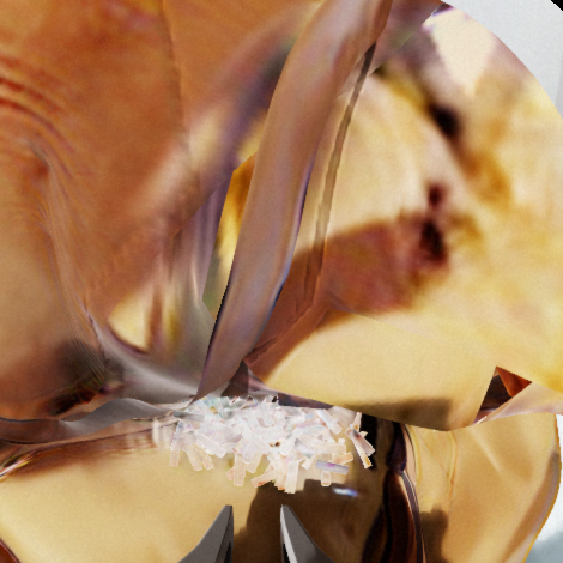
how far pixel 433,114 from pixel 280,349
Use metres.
~0.059 m

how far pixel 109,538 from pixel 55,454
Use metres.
~0.061 m

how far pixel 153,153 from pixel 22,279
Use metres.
~0.143 m

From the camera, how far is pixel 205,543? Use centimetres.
~6.0 cm

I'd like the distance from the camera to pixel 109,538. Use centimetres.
~7.8 cm

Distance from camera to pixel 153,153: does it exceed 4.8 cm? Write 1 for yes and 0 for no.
1

